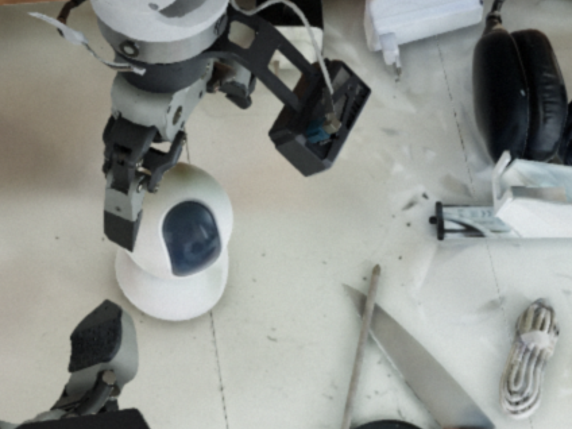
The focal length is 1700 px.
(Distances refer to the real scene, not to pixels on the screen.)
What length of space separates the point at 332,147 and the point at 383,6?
1.076 ft

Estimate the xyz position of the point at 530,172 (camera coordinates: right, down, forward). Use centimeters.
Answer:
(17.9, -3.1, 124.2)

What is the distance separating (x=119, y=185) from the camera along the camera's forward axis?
103.8cm

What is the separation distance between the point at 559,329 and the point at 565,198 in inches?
3.83

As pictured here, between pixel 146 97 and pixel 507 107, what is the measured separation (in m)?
0.34

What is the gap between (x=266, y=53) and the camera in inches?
39.21

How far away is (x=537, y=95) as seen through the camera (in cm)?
124.2

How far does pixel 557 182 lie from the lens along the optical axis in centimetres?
125.4

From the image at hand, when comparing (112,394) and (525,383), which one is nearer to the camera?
(112,394)

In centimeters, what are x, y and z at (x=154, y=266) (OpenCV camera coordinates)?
(-8.9, 3.5, 115.7)

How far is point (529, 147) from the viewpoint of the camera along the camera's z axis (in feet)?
4.11

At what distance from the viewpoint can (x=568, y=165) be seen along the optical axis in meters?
1.25

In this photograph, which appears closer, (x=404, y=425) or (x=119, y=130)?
(x=119, y=130)

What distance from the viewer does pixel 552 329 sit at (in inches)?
47.62

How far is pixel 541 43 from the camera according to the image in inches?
49.79

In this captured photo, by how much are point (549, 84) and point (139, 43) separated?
0.40m

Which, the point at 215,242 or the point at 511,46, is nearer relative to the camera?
the point at 215,242

